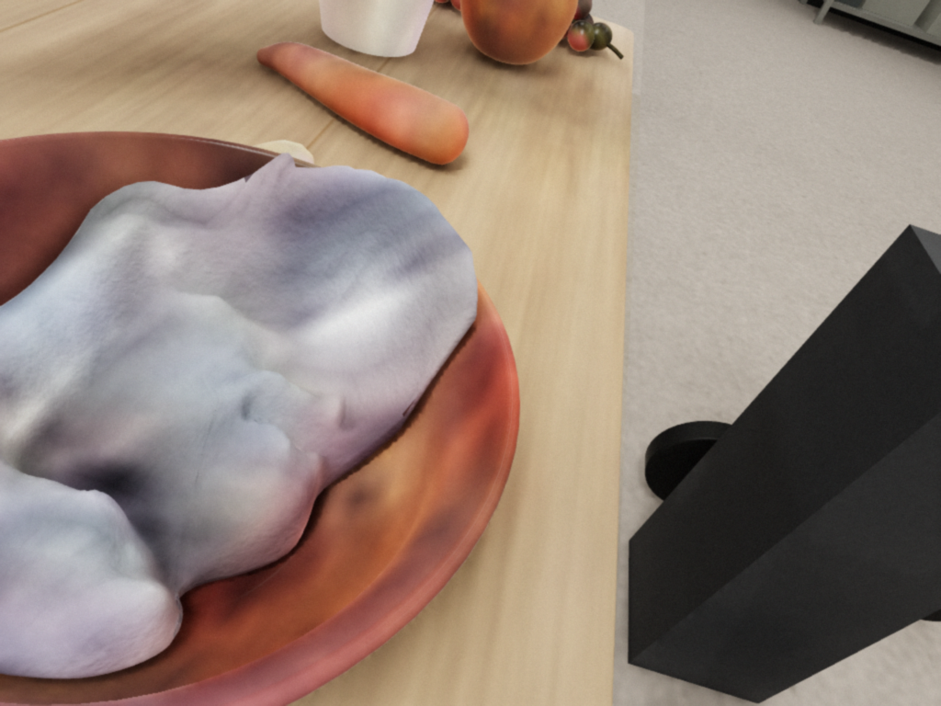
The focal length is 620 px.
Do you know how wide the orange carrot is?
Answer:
Around 2.7 centimeters.
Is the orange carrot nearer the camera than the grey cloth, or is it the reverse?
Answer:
The grey cloth.
